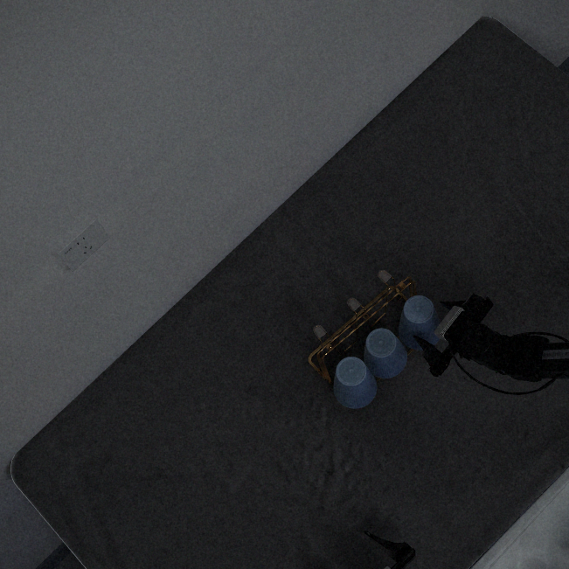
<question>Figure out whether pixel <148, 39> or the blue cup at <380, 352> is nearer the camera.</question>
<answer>Pixel <148, 39>.</answer>
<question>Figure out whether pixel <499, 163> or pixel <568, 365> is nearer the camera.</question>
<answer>Pixel <568, 365>.</answer>
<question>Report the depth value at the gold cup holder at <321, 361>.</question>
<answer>Approximately 7.4 ft.</answer>
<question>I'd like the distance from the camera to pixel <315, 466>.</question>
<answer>Approximately 7.7 ft.</answer>
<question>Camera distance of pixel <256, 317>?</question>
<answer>Approximately 8.1 ft.</answer>
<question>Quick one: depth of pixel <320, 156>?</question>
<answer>Approximately 8.2 ft.</answer>
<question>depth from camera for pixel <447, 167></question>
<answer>Approximately 8.3 ft.</answer>
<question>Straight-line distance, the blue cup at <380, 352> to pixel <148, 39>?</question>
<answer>Approximately 2.6 ft.</answer>
